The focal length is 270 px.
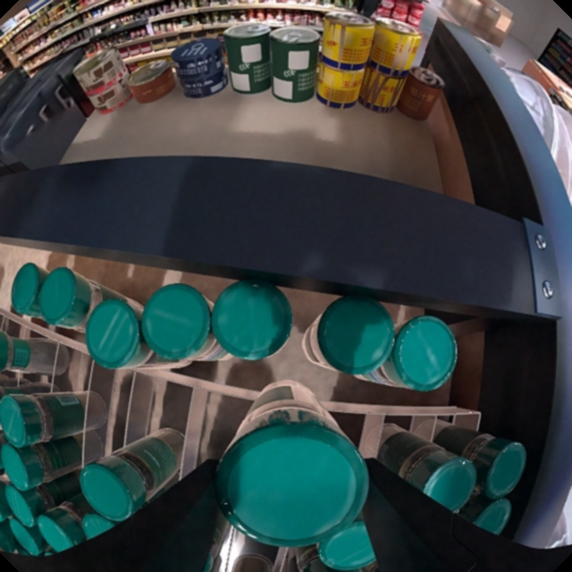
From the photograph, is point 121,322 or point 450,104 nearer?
point 121,322

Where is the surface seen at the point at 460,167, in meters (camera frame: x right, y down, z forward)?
(0.239, -0.162, 0.290)

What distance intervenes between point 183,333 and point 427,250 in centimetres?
13.5

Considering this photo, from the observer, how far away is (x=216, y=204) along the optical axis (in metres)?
0.13

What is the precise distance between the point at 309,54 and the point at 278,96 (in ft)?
0.31

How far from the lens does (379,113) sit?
35.1 centimetres

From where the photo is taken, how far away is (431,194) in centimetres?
13.7

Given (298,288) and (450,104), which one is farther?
(450,104)

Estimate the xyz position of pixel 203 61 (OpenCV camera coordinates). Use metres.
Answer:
(-0.124, -0.338, 0.293)

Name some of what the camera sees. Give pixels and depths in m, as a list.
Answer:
- green topped spice jar (278, 498): 0.055 m

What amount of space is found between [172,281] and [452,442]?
0.29 m

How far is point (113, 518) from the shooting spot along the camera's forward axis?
0.313 ft

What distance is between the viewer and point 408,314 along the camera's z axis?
25.3 centimetres

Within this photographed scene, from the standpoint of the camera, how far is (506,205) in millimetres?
195

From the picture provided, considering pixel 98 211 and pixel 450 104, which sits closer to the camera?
pixel 98 211

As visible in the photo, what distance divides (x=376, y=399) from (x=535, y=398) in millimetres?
146

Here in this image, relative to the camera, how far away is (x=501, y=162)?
0.19 metres

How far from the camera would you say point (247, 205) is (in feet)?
0.44
